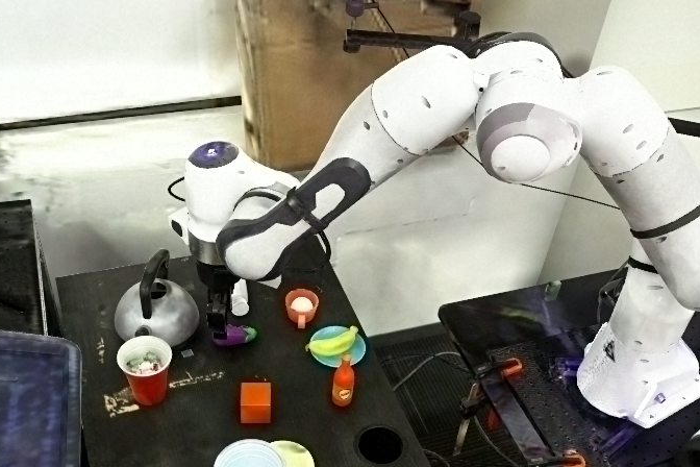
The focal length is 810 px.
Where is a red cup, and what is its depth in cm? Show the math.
Pixel: (152, 392)
Edges: (134, 337), (164, 395)
Size in the image = sqrt((164 - 134)^2 + (395 - 337)^2) = 65 px
Physical size ≈ 10.8 cm
Depth = focal length * physical size / size in the image = 810 * 10.8 / 65 = 134.6 cm
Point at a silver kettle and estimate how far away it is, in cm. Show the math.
Pixel: (158, 314)
Edges: (114, 327), (185, 290)
Size in the image = sqrt((185 - 114)^2 + (327 - 290)^2) = 80 px
Physical size ≈ 13.1 cm
Depth = focal length * physical size / size in the image = 810 * 13.1 / 80 = 132.6 cm
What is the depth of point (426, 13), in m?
1.722
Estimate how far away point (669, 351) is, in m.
1.252
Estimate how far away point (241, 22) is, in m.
1.602
